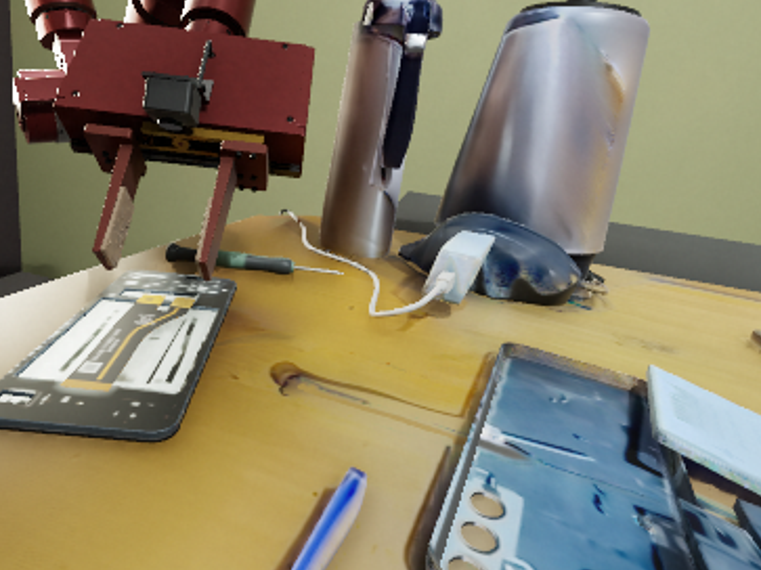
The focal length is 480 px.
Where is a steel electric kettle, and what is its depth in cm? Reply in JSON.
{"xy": [571, 164], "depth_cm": 37.2}
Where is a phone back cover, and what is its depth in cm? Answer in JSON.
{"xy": [592, 478], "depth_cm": 17.8}
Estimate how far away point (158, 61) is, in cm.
28.6
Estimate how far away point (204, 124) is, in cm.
26.9
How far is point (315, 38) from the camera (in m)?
1.738
